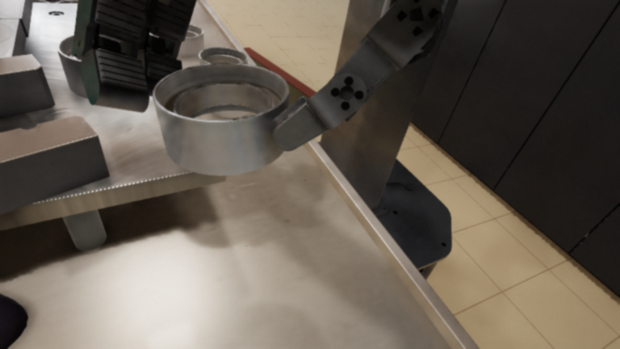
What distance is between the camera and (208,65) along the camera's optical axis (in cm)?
20.4

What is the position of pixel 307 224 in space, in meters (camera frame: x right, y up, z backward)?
(-0.003, -0.047, -0.321)

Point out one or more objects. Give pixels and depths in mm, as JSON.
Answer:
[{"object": "silver metal ring", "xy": [208, 85], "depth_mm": 202}]

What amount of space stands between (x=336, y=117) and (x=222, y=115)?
31.7 cm

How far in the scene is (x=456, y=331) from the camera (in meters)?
0.247

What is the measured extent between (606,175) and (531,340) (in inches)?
25.96

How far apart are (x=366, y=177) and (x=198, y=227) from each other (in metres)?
0.539

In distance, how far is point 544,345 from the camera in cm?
113.1

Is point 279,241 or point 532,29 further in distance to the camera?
point 532,29

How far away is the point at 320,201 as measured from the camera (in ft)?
1.139

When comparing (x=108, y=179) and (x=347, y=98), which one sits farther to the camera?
(x=108, y=179)

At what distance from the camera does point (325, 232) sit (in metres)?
0.317

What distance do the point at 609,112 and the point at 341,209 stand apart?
4.495 ft

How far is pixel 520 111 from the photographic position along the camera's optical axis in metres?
1.488

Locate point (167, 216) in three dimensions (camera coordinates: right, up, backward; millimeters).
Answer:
(-126, -37, -303)

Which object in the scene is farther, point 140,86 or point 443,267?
point 443,267

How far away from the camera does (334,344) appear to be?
239 millimetres

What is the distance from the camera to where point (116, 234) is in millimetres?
280
